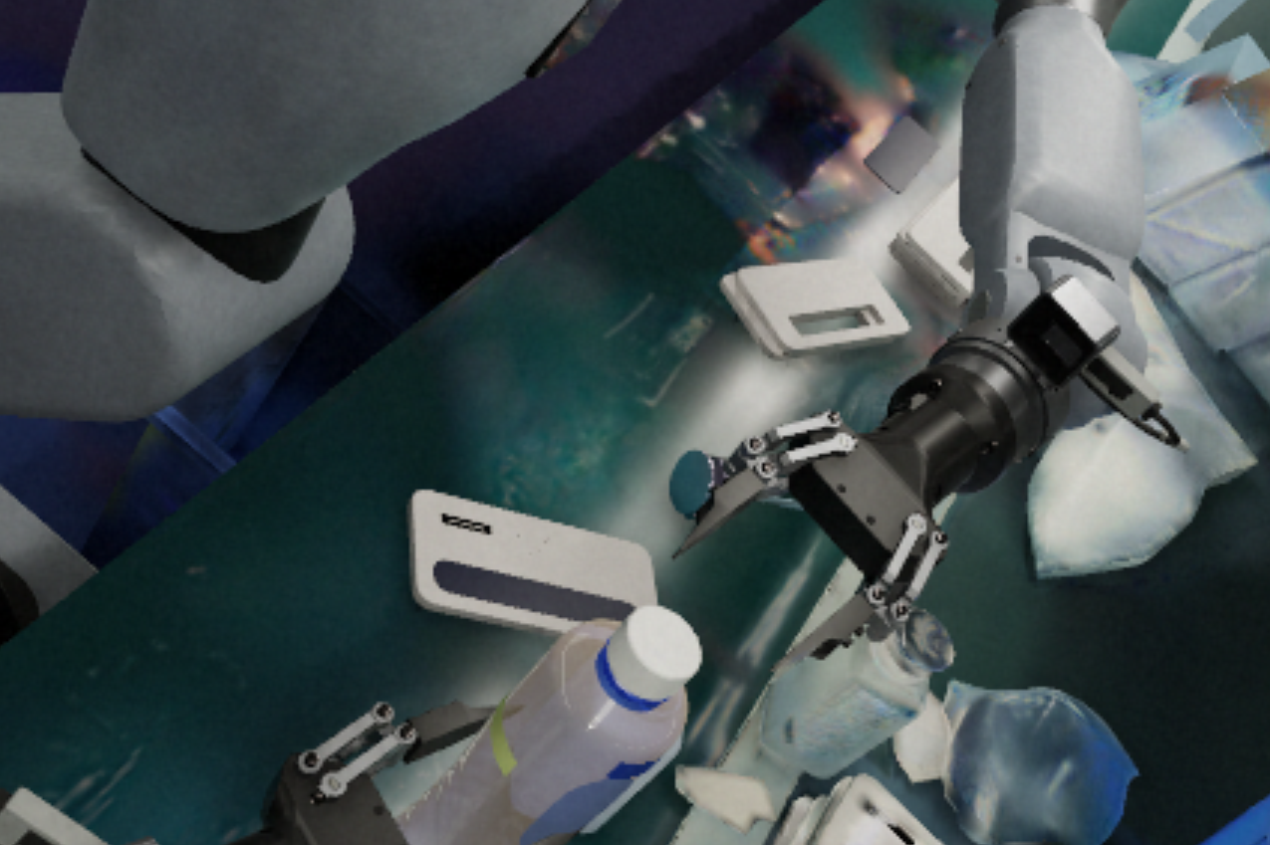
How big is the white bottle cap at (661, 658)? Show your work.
Actual size ≈ 3.6 cm
Opposite edges: (624, 621), (686, 683)
Size in the image = sqrt((686 - 624)^2 + (683 - 621)^2) = 88 px
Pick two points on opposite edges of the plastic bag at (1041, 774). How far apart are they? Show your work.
Actual size ≈ 12.3 cm
Opposite edges: (944, 768), (1129, 781)
Size in the image = sqrt((1129 - 944)^2 + (781 - 768)^2) = 185 px
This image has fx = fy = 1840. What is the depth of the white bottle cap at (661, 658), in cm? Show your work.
Distance from the camera = focal length * actual size / size in the image = 1840 * 3.6 / 88 = 75.3 cm
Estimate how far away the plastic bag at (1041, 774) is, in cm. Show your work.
Distance from the camera = focal length * actual size / size in the image = 1840 * 12.3 / 185 = 122.3 cm
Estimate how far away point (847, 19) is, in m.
1.83
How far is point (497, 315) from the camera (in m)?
1.21
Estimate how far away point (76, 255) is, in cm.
93.0
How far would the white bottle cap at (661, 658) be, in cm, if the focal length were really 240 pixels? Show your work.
Distance from the camera = focal length * actual size / size in the image = 240 * 3.6 / 88 = 9.8 cm
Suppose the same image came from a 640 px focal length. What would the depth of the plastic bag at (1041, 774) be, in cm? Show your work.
Distance from the camera = focal length * actual size / size in the image = 640 * 12.3 / 185 = 42.6 cm
